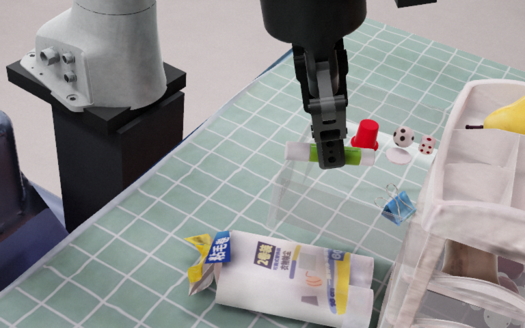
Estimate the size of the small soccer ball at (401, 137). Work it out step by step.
Actual span ≈ 2.4 cm
Endpoints: (392, 137), (414, 137)
Span in the image = 414 − 392 = 22 px
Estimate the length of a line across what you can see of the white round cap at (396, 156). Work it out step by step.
Actual span ≈ 2.9 cm
Endpoints: (385, 156), (410, 156)
Span in the image = 410 − 385 = 25 px
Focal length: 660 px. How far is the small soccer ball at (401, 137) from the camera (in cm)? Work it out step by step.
Depth = focal length × actual span / span in the image = 660 × 2.4 / 22 = 72.0 cm
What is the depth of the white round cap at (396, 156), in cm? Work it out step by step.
Depth = focal length × actual span / span in the image = 660 × 2.9 / 25 = 76.6 cm
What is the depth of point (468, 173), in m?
0.581
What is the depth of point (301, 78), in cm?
48.6
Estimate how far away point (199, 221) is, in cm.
79.6
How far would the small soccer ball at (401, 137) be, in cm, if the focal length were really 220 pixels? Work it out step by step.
Depth = focal length × actual span / span in the image = 220 × 2.4 / 22 = 24.0 cm
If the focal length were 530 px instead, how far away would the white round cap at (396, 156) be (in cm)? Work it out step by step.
Depth = focal length × actual span / span in the image = 530 × 2.9 / 25 = 61.5 cm
